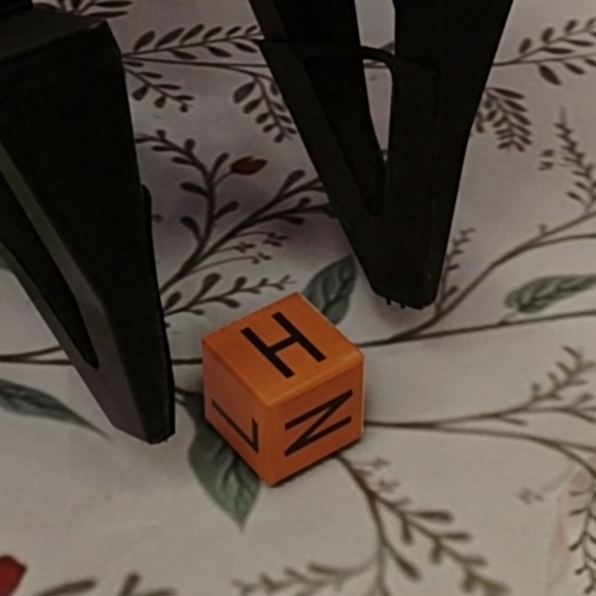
Is the camera closer to point (x=195, y=211) than to point (x=226, y=540)? (yes/no) No
What's the length of the vector from point (x=497, y=539) to point (x=300, y=260)? About 2.9 inches
Is the separation between point (x=300, y=260) and the camera under 6.8 inches? (yes/no) No
Kindly provide the distance between point (x=195, y=165) and point (x=586, y=39). About 3.7 inches
Depth of point (x=195, y=165) from the viewer? About 14.7 inches
